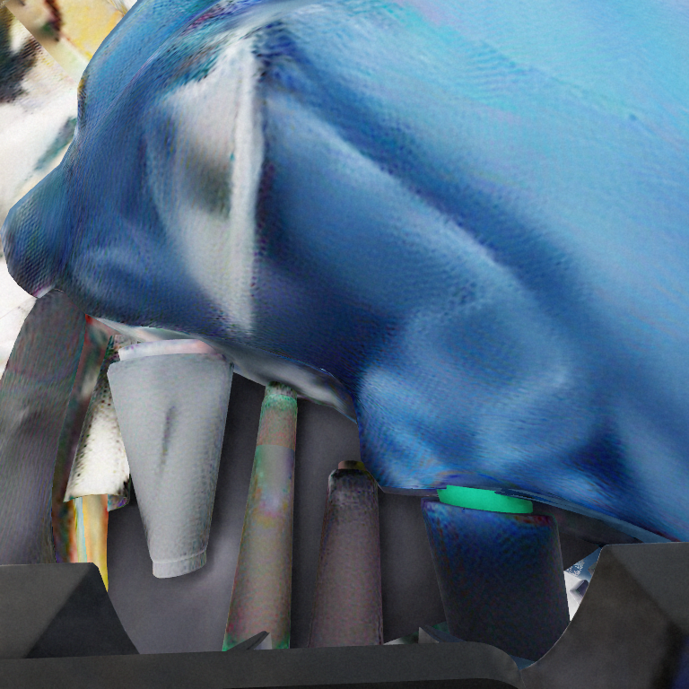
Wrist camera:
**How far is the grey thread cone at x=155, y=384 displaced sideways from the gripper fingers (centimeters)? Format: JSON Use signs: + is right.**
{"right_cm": -8.6}

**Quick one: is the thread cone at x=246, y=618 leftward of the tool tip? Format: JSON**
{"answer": true}

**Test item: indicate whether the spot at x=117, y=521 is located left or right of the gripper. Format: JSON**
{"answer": "left"}

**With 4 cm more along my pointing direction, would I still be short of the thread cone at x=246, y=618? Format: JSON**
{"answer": true}

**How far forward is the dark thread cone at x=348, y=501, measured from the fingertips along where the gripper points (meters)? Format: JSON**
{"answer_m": 0.079}

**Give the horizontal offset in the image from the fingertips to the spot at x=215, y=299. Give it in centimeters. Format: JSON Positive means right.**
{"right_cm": -5.5}

